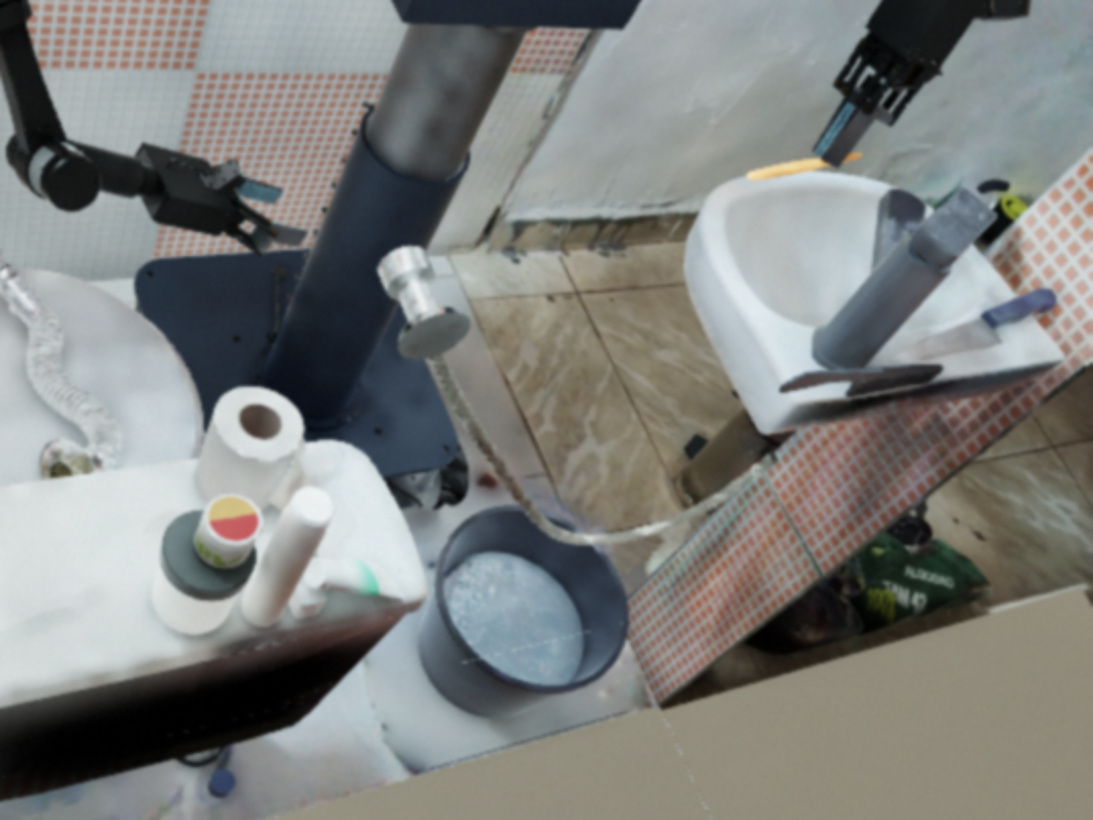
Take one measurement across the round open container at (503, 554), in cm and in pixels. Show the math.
Actual size ~ 33.0 cm
Edges: (435, 579), (610, 669)
Size in pixels = sqrt((610 - 435)**2 + (669 - 579)**2) = 197 px
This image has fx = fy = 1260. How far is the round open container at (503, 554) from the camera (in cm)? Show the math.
Distance = focal length * actual size / size in pixels = 1260 * 33.0 / 197 = 211.1 cm
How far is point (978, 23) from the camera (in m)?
2.791
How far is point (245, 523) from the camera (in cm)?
117.8
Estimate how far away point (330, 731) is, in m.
2.135
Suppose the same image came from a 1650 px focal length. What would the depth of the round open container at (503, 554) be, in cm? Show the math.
Distance = focal length * actual size / size in pixels = 1650 * 33.0 / 197 = 276.4 cm
